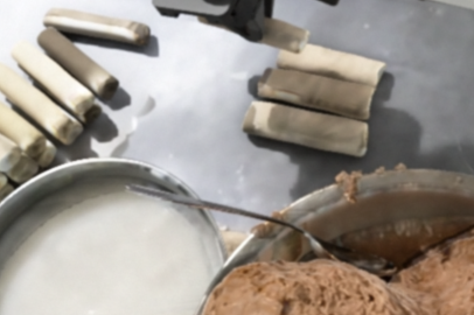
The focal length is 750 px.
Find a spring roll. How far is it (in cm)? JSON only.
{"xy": [281, 34], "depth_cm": 60.6}
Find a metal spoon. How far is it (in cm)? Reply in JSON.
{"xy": [339, 254], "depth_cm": 50.9}
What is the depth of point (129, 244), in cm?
55.3
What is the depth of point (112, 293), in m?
0.537
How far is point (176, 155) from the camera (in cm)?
64.3
